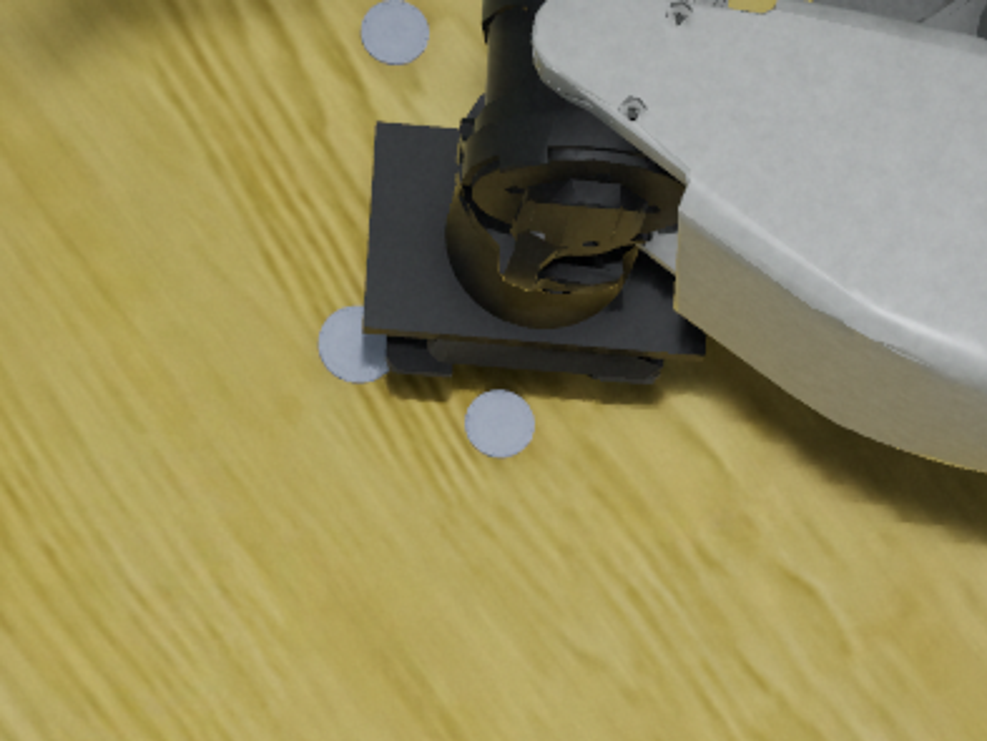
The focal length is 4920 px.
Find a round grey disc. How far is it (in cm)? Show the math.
Location: (496, 425)
Edges: (465, 423), (534, 423)
Apparent span = 534 - 465 = 69 px
Real span ≈ 2.2 cm
Depth = focal length * real span / apparent span = 4920 * 2.2 / 69 = 156.9 cm
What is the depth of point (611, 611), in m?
1.55
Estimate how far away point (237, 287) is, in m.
1.56
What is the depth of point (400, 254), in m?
1.46
